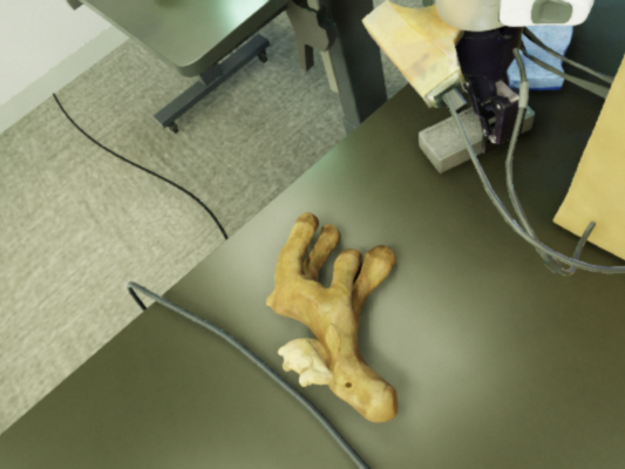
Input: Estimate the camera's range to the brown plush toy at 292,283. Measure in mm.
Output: 475
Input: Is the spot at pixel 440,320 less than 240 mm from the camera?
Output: nope
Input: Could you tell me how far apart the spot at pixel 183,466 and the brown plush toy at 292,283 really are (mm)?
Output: 219
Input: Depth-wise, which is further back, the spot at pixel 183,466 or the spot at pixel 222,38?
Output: spot at pixel 222,38
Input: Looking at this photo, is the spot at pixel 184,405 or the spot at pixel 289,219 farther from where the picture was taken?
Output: spot at pixel 289,219
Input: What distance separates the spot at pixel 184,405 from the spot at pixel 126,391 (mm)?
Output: 80
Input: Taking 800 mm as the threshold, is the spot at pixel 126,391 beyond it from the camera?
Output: nope
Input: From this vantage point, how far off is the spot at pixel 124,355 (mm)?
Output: 543
